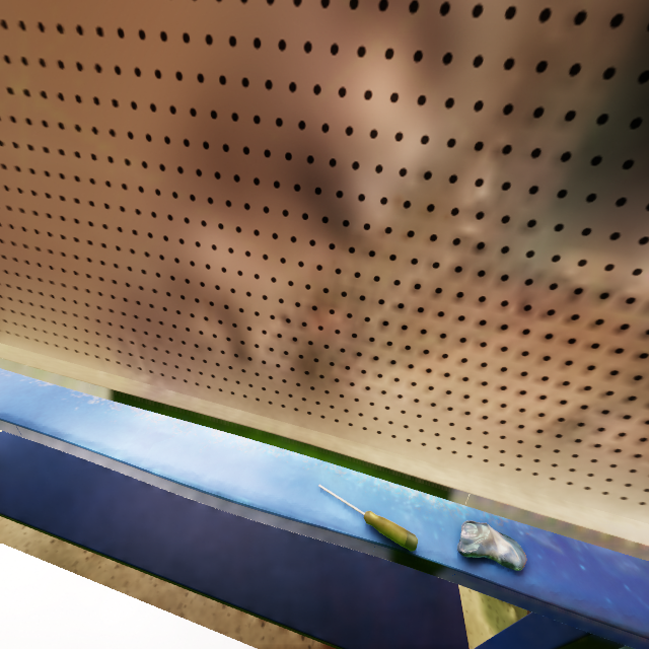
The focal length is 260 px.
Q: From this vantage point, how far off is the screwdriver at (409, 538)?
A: 12.7 inches.
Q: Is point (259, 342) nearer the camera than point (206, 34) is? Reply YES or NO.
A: NO.
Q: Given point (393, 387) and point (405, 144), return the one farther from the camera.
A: Point (393, 387).
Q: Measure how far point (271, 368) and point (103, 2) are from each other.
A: 10.7 inches.
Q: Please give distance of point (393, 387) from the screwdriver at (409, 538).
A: 9.0 inches.
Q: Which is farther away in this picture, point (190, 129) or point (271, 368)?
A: Point (271, 368).
